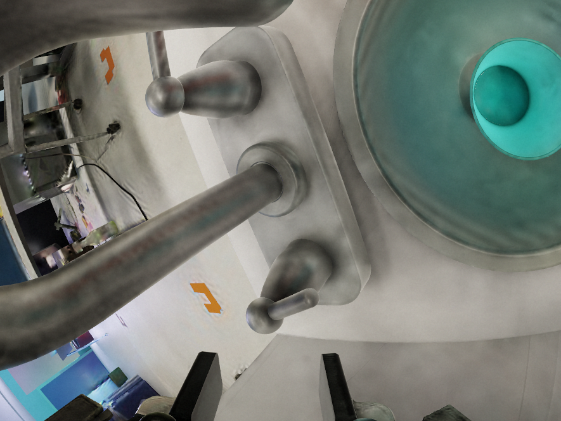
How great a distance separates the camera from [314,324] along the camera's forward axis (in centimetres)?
19.8

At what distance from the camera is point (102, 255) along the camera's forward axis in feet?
0.233

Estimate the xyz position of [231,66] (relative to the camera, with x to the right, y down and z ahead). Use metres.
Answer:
(-0.022, -0.063, 0.117)

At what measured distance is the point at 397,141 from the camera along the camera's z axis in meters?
0.143

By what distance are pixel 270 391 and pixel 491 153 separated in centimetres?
20.2

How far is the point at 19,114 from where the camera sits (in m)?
0.671

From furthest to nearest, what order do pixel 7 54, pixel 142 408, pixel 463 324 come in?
pixel 463 324
pixel 142 408
pixel 7 54

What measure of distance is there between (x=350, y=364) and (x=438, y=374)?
0.057 metres

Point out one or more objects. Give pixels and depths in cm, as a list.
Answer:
- teal cup (504, 94): 12.5 cm
- faucet handle (205, 83): 10.8 cm

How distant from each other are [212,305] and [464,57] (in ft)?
4.022

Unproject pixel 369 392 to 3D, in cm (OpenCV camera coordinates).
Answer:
(4.9, 10.2, 13.7)

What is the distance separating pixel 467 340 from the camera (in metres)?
0.137

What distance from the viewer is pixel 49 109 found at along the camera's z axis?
1.083m

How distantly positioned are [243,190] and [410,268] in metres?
0.095

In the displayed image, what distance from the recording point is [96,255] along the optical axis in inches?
2.77

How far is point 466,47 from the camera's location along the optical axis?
0.128 m

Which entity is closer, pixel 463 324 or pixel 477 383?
pixel 477 383

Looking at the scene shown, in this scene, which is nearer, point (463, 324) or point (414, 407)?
point (414, 407)
